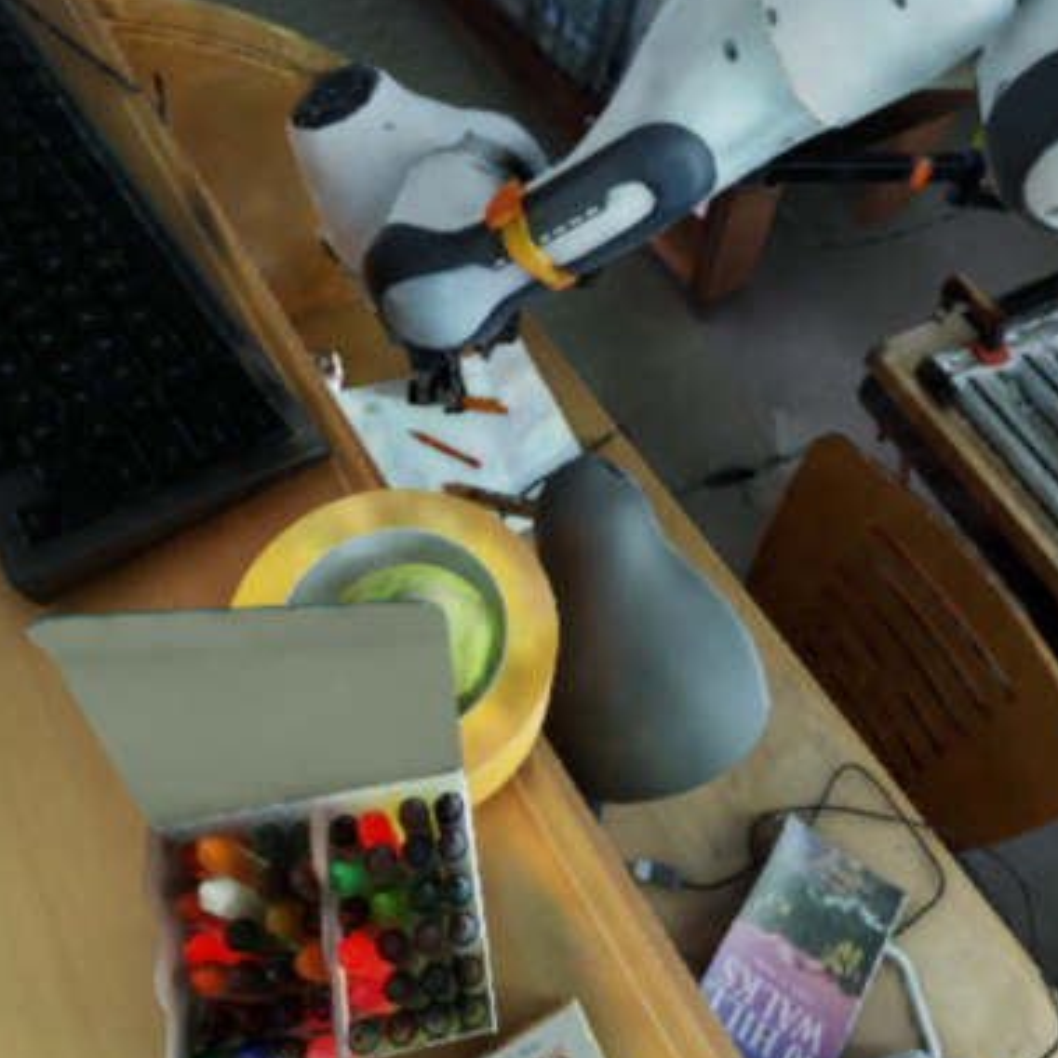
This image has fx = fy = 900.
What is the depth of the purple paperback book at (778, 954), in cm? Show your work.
Physical span: about 10.9 cm
Opposite edges: (726, 927), (862, 997)
Apparent span = sqrt((862 - 726)^2 + (997 - 927)^2) = 153 px
Depth = focal length * physical span / apparent span = 900 * 10.9 / 153 = 64.1 cm
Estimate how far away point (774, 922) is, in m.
0.68
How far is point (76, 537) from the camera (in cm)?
34.0
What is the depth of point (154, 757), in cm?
18.9
